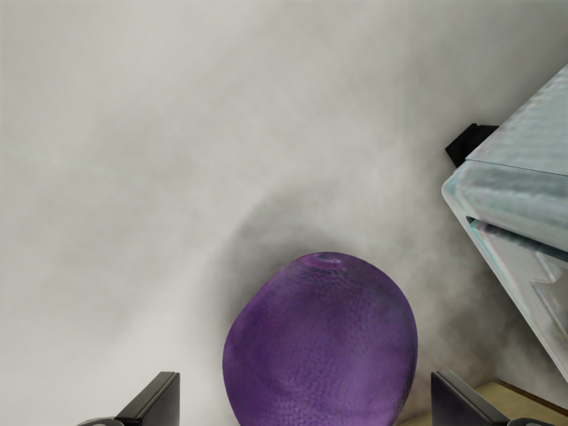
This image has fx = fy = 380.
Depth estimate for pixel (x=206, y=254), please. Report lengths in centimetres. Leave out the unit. 16.6
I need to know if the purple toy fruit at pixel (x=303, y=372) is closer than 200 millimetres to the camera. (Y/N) Y
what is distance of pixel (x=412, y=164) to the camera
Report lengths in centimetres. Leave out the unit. 18.1
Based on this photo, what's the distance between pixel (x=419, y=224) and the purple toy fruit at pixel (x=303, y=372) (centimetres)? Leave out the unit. 9.9
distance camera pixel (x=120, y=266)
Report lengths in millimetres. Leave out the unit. 157
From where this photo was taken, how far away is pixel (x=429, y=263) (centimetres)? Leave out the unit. 19.8
